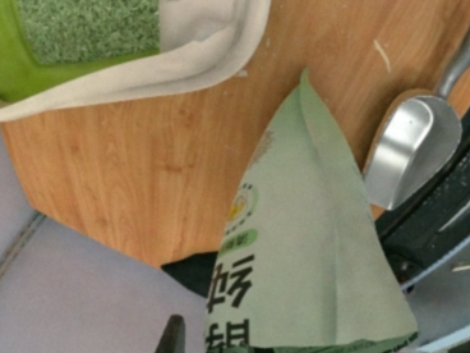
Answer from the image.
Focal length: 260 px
(1) In the direction the gripper is pointing, how far off is the grey scoop near 396,166? No need to be exact. Use a full sentence.
Solution: The grey scoop near 396,166 lies ahead of the gripper tips, along the gripper axis, by 15 cm.
(2) If the hand keeps moving straight where it points, how far until the fingertips are level with the surface at 165,260? No need to be exact. Use a full sentence.
Solution: The along-axis distance from the fingertips to the surface at 165,260 works out to 37 cm.
(3) Looking at this frame, how far are the fingertips from the surface at 377,149? No need to be exact. Tell me briefly.
Solution: The surface at 377,149 lies roughly 24 cm from the fingertips.
